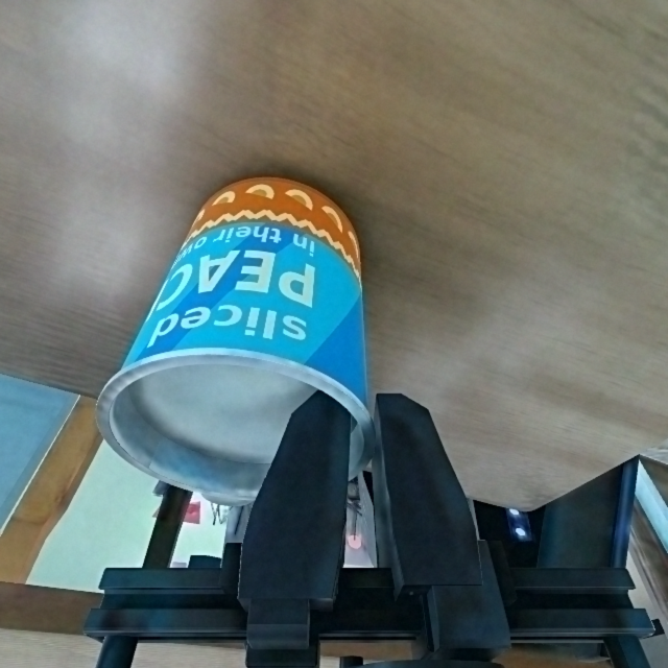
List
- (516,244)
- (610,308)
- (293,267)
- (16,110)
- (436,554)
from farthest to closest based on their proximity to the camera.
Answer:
(610,308), (516,244), (16,110), (293,267), (436,554)

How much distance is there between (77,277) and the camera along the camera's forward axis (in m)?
0.17

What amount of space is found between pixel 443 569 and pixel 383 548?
20mm

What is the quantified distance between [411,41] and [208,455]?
0.443ft

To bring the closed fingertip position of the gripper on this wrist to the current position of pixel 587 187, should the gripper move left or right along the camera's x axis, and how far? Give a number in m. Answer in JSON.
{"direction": "right", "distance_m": 0.082}

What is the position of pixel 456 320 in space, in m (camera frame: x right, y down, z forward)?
(0.056, -0.006, 0.187)

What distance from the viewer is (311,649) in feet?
0.22

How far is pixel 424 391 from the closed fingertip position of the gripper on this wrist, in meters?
0.12

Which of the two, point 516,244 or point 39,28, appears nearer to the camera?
point 39,28

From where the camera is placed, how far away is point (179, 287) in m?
0.10

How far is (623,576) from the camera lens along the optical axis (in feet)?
0.25

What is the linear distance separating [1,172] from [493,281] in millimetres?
185

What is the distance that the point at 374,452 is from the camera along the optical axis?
10.3cm

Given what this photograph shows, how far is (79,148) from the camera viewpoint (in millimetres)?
134

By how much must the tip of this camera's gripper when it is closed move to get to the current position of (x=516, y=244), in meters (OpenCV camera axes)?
(0.064, -0.056, 0.052)

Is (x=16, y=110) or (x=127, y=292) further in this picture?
(x=127, y=292)

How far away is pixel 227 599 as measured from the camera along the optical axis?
0.253 ft

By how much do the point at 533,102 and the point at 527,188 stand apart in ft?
0.09

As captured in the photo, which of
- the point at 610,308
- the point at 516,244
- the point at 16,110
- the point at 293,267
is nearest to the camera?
the point at 293,267

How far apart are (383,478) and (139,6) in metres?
0.14

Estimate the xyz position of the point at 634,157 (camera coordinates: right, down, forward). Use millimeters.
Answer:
(101, -60, 138)

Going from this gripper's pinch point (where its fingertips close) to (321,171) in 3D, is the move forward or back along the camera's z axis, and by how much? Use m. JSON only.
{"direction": "forward", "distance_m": 0.032}

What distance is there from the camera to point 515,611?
0.07 metres

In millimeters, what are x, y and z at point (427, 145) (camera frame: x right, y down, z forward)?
(31, -62, 135)

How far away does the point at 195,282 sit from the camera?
99 mm

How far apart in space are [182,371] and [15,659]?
0.21 metres

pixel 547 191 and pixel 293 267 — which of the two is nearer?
pixel 293 267
